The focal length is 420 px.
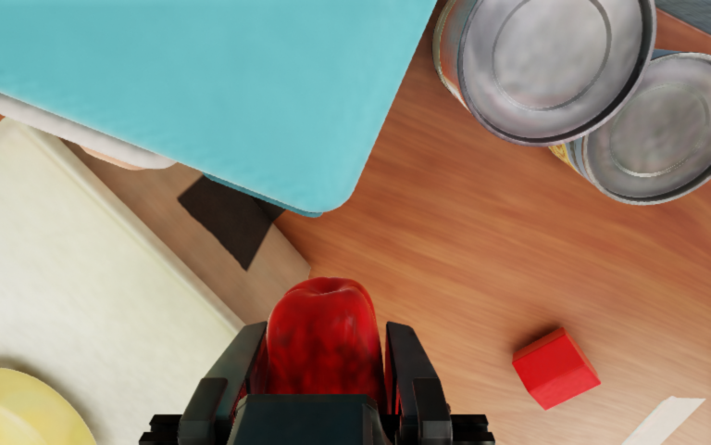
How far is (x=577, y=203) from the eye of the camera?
0.838 feet

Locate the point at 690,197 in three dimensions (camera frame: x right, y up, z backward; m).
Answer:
(0.200, 0.015, -0.250)

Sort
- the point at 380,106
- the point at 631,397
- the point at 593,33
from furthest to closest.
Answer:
the point at 631,397
the point at 593,33
the point at 380,106

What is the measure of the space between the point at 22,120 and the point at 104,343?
109mm

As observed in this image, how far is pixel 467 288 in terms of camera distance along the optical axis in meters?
0.286

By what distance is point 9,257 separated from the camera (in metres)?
0.168

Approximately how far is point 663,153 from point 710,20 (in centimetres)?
6.6

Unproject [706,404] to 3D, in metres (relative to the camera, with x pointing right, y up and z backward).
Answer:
(0.270, -0.140, -0.321)

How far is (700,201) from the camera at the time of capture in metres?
0.251

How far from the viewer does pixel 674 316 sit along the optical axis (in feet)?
0.943

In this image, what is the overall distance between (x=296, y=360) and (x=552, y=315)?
0.739 feet

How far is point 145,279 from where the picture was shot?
0.169m

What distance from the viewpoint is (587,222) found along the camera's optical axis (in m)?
0.260

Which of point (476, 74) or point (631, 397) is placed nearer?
point (476, 74)

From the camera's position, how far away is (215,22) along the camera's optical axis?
0.095 m

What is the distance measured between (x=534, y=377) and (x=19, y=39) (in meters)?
0.304

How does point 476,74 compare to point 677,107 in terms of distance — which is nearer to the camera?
point 476,74
